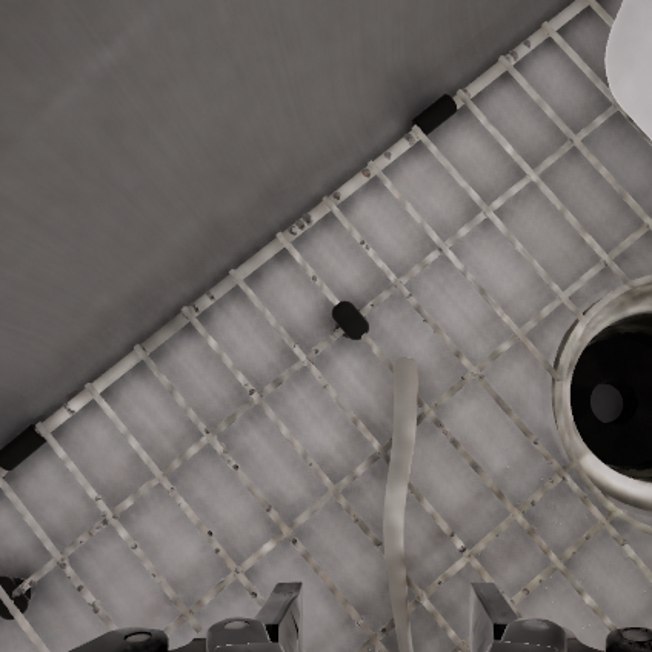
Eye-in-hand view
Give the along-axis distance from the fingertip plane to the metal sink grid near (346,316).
9.4 centimeters forward.

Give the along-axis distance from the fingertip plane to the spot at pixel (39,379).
8.9 centimeters forward.

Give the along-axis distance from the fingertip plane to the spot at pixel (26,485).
11.0 centimeters forward.

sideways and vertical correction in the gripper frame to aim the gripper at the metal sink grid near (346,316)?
Shift 1.7 centimeters left and 10.2 centimeters up.

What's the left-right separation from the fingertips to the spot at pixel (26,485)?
Around 16.5 centimeters left.

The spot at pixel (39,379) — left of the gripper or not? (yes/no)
Yes.

